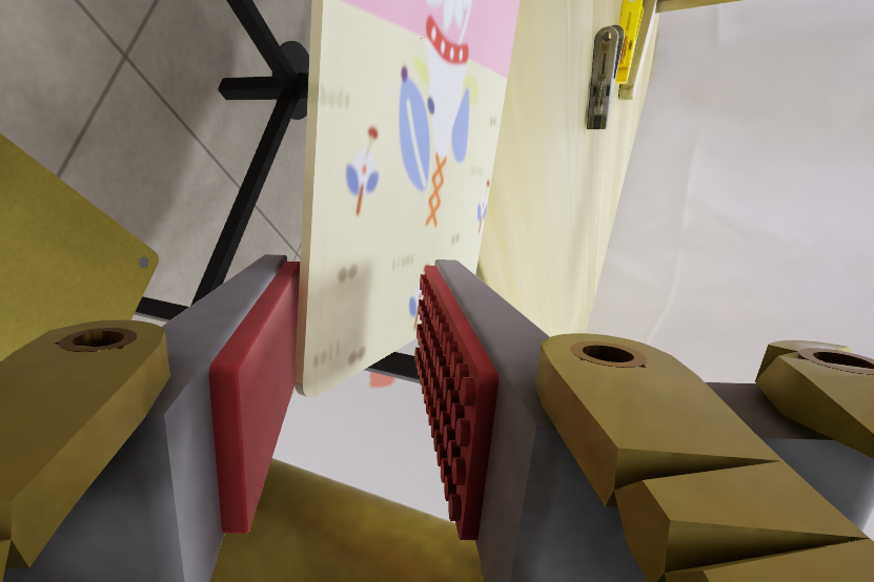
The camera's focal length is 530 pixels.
From the hand camera, give the grey clip at pixel 608,60's vertical offset from the gripper centerline.
=> Up: 0.078 metres.
Which ways, and how much each, should the gripper shift so its fingertips land on the point at 507,9?
=> Right: 0.038 metres, then up: 0.066 metres, then forward: 0.062 metres.
Gripper pointing at the point at 473,159 with under 0.02 metres of offset from its axis? Yes or no?
=> No.
Is the grey clip at pixel 608,60 still farther away than 0.32 metres along the line the tool tip is pointing? Yes or no?
=> No.
Give the straight-line distance between the point at 499,50 and the tool tip.
=> Around 0.090 metres.
Is the grey clip at pixel 608,60 on the left or right of the gripper as seen in the photo?
=> Right.
From the fingertips, how far forward (along the gripper axis) is the point at 473,159?
=> Around 0.053 metres.
